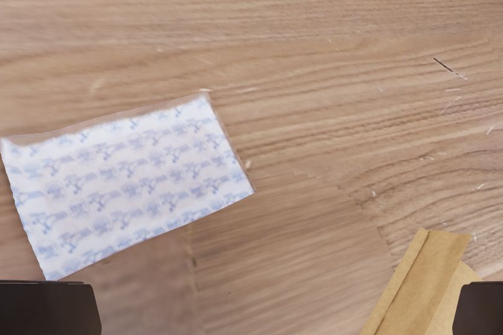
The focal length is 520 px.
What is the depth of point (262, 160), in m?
0.32
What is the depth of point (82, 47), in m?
0.29
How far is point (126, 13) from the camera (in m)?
0.31
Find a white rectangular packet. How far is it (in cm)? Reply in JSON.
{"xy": [106, 173], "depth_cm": 27.0}
